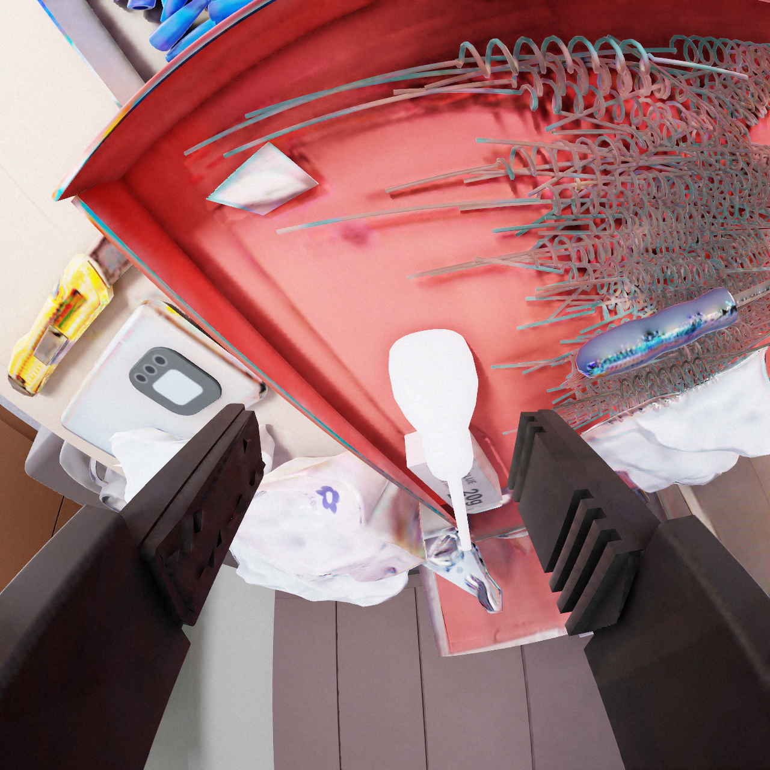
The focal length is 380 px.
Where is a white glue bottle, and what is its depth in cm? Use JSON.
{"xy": [417, 360], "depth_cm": 15.3}
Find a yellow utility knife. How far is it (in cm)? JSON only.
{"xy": [38, 359], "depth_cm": 14.6}
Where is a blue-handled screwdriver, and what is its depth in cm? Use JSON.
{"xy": [652, 333], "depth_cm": 13.4}
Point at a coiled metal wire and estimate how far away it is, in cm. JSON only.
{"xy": [620, 61], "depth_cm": 5.9}
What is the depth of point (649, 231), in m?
0.118
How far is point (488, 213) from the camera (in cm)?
12.4
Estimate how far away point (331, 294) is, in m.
0.150
